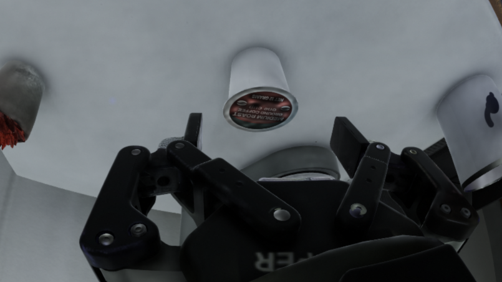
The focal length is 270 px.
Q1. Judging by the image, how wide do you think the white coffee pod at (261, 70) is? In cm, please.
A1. 4.5

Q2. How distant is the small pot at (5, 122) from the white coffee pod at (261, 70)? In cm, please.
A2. 20.4

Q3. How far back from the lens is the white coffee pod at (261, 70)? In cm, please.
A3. 17.1

